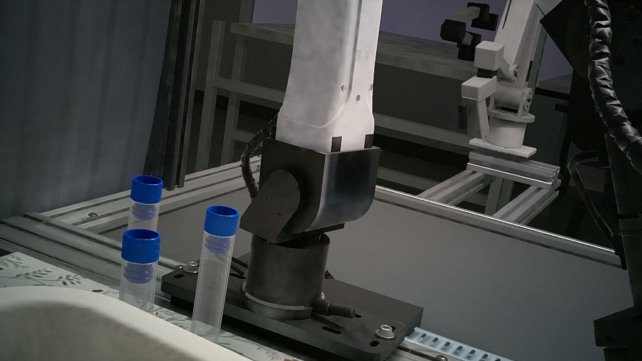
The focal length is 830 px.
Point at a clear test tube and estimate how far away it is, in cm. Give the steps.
Pixel: (212, 291)
Edge pixels: (197, 285), (226, 289)
Size in the image = sqrt((226 - 197)^2 + (289 - 285)^2) = 29 px
True size ≈ 1.4 cm
Distance = focal length * true size / size in the image = 830 * 1.4 / 29 = 40.1 cm
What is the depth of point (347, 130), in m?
0.602
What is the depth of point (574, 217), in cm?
182.4
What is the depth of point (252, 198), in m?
0.730
